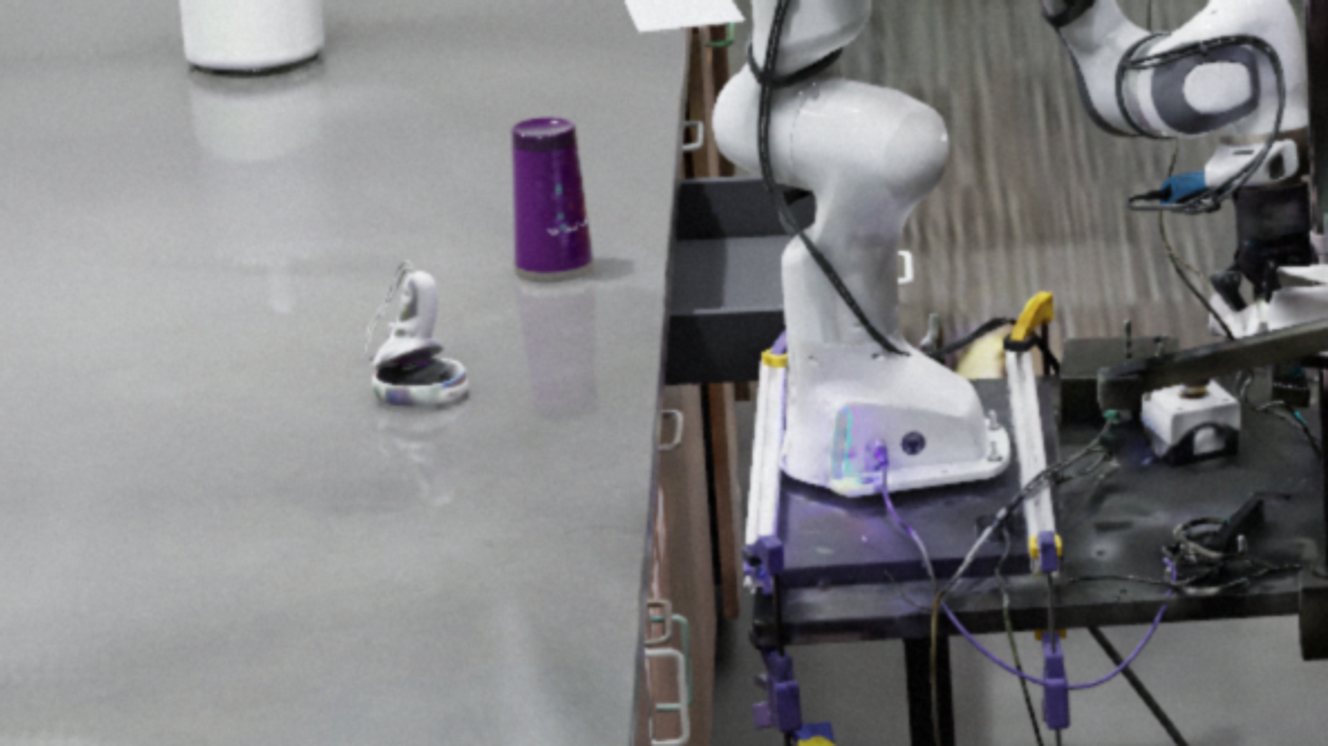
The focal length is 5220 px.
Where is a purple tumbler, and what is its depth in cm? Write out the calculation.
Pixel: (538, 180)
Edges: (550, 116), (553, 282)
Span in pixels = √((553 − 550)² + (282 − 116)²) = 166 px
Real span ≈ 17.2 cm
Distance from the camera = focal length × real span ÷ span in pixels = 5220 × 17.2 ÷ 166 = 540.9 cm
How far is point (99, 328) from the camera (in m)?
5.364
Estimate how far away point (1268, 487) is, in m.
5.087
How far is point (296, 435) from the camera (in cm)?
505.6
